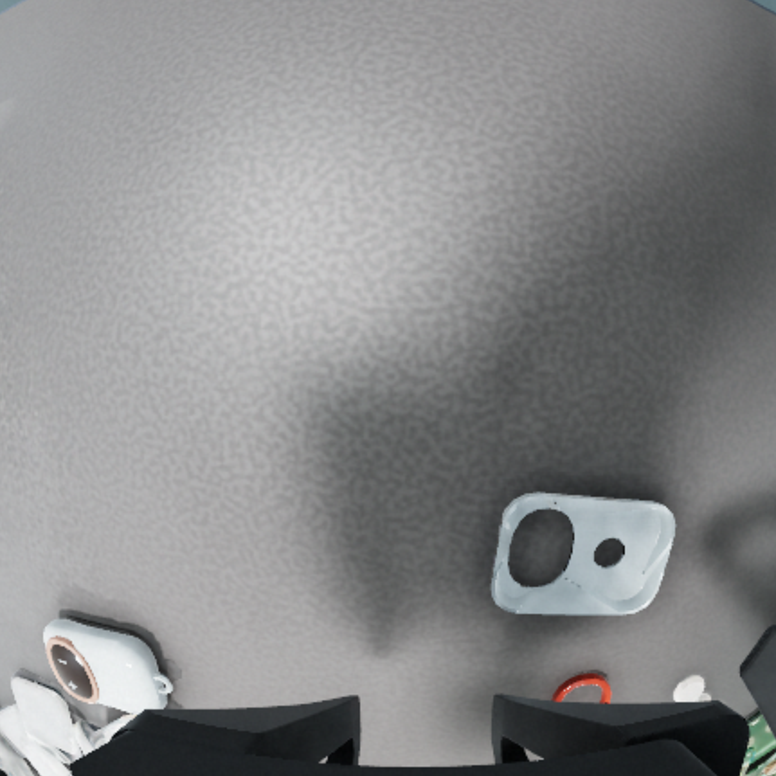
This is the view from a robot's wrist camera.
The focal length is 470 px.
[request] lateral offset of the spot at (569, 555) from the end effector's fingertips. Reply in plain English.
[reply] The sideways correction needed to align the end effector with the spot at (569, 555) is 4.2 centimetres right.
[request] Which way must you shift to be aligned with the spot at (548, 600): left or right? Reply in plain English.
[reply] With respect to the fingers, the spot at (548, 600) is located on the right.
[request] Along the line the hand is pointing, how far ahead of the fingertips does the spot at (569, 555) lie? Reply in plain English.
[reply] Measured along the approach axis, the fingertips are short of the spot at (569, 555) by 1.2 centimetres.
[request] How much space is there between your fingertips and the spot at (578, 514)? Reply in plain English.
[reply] The distance separating the spot at (578, 514) from the fingertips is 7.0 centimetres.
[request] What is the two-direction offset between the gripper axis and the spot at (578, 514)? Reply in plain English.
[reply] To line the gripper up with the spot at (578, 514) in its own frame, it should move 4.2 centimetres right and 5.6 centimetres up.
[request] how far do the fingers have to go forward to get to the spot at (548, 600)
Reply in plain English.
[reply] In the pointing direction, the distance still to close between the jaws and the spot at (548, 600) is 1.3 centimetres.
